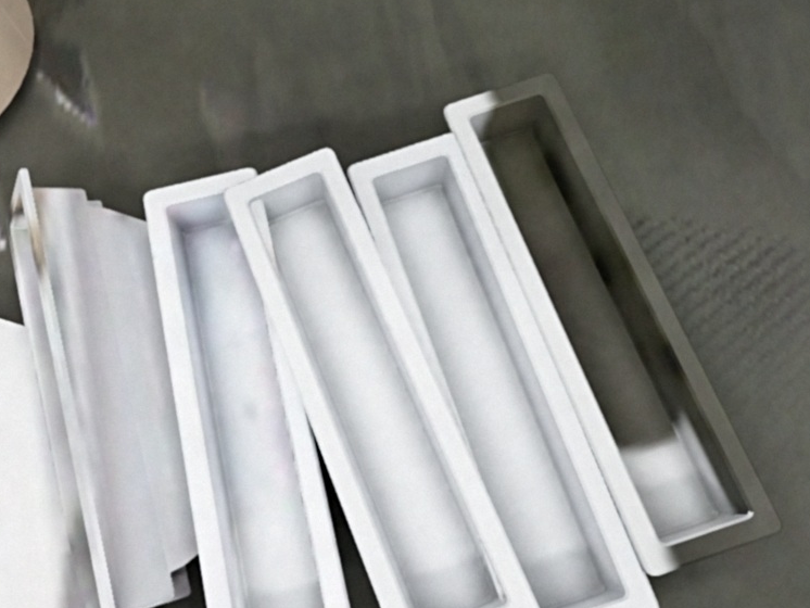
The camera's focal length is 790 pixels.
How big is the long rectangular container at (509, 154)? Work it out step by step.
Actual span ≈ 13.6 cm
Opposite edges: (509, 84), (716, 554)
Apparent span = √((716 - 509)² + (554 - 84)²) = 514 px
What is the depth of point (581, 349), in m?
0.219
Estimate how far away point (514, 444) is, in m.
0.214
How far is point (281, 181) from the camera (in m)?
0.226
